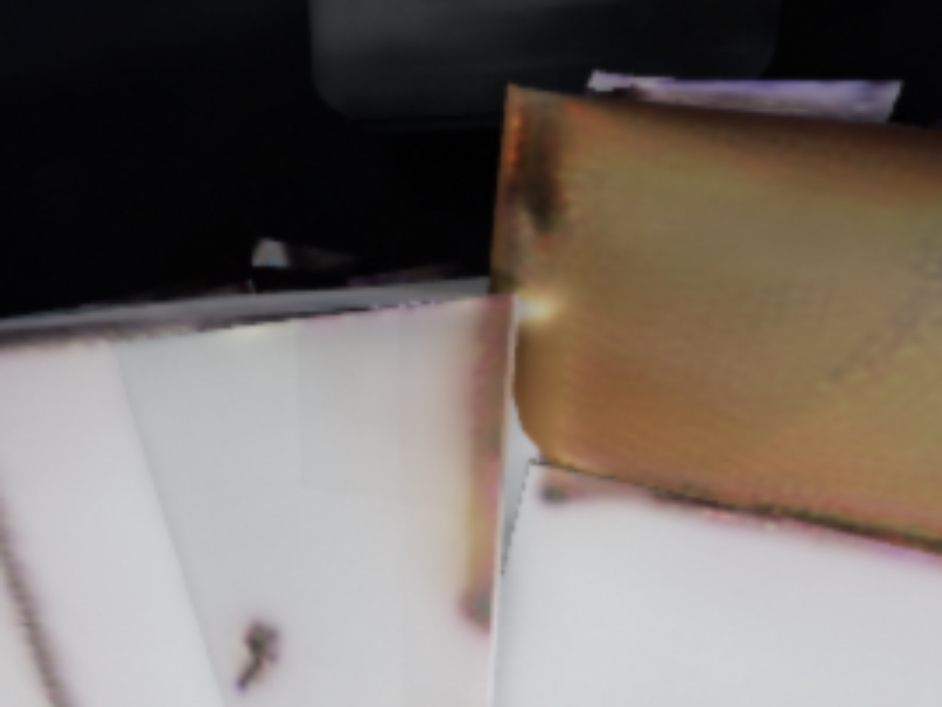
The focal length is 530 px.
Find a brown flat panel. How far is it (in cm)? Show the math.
Location: (873, 260)
Edges: (891, 545), (929, 129)
Apparent span = sqrt((929 - 891)^2 + (545 - 129)^2) = 418 px
True span: about 15.0 cm
Distance = focal length * true span / apparent span = 530 * 15.0 / 418 = 19.0 cm
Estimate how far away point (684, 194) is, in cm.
18.8
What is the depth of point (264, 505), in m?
0.255
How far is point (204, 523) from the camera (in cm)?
26.4
